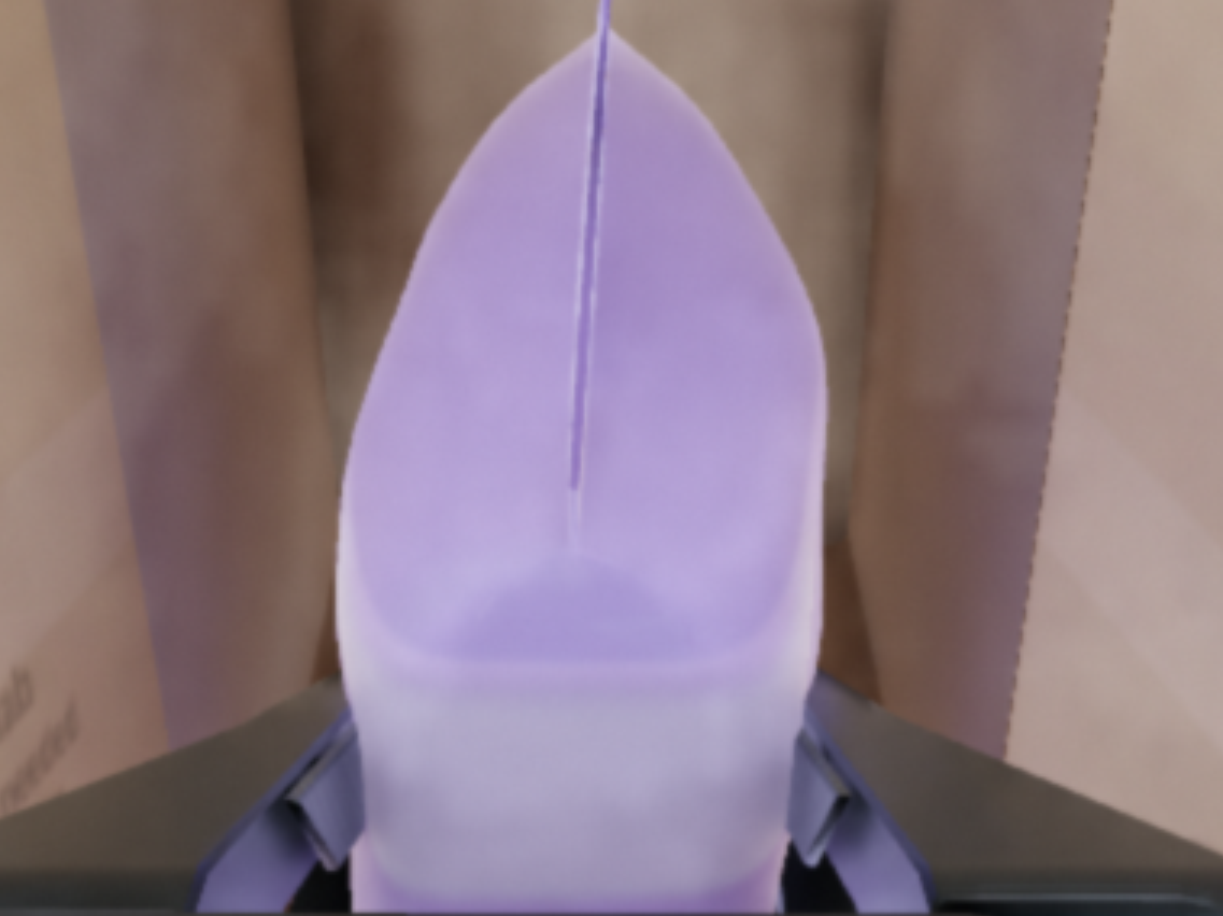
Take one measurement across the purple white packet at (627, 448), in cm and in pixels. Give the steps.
Actual size ≈ 4.1 cm
Edge pixels: (349, 448), (826, 448)
Size in pixels = 826 - 349 = 477 px
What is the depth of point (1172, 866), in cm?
11.4
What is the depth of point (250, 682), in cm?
28.2
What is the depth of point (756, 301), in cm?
16.4
